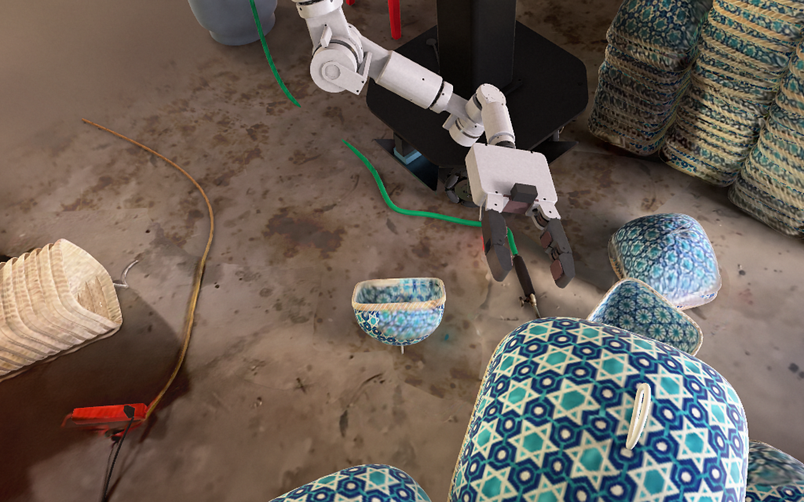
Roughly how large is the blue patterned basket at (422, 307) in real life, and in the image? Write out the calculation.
Real size ~ 19.5 cm
Opposite edges: (355, 316), (442, 316)
Apparent size = 442 - 355 = 87 px
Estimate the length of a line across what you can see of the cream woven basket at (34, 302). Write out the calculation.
Real size ~ 26.6 cm
Opposite edges: (26, 252), (64, 349)
Apparent size = sqrt((64 - 26)**2 + (349 - 252)**2) = 104 px
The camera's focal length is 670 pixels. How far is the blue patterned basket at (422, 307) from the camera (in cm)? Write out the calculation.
Depth = focal length * real size / apparent size = 670 * 19.5 / 87 = 150.2 cm
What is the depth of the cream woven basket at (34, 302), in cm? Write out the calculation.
Depth = focal length * real size / apparent size = 670 * 26.6 / 104 = 171.4 cm
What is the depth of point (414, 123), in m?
1.70
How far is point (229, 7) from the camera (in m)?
2.19
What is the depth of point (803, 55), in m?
1.36
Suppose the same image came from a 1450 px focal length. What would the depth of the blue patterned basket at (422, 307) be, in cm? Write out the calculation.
Depth = focal length * real size / apparent size = 1450 * 19.5 / 87 = 325.0 cm
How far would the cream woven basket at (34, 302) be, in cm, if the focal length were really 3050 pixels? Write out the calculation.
Depth = focal length * real size / apparent size = 3050 * 26.6 / 104 = 780.1 cm
